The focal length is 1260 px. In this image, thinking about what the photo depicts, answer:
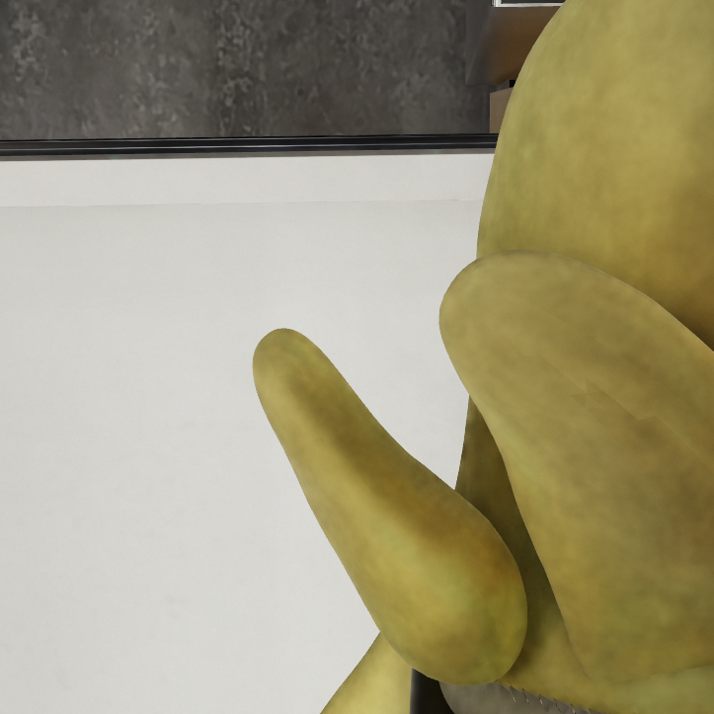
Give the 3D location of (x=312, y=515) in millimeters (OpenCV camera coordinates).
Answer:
(-17, 60, 477)

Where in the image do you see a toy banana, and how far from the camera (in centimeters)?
[679,602], 11.7 centimeters

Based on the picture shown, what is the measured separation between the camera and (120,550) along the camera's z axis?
1.583ft

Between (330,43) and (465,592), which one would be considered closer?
(465,592)

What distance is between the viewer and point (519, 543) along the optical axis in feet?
0.441

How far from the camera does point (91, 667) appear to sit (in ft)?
1.613

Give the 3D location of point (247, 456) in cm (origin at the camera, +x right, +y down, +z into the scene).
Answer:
(-4.1, 3.7, 47.4)

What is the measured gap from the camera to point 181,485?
477 mm

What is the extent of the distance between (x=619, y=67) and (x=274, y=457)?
14.23 inches

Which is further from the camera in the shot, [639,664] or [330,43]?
[330,43]

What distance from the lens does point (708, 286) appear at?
0.399 feet

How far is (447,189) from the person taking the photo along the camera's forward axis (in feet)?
1.182

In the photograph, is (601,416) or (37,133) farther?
(37,133)

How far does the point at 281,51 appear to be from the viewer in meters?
1.142

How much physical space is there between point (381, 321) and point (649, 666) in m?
0.343

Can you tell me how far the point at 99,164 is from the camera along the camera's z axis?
0.363 meters

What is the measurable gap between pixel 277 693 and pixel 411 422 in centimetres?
12.1

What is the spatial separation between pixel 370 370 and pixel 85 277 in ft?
0.359
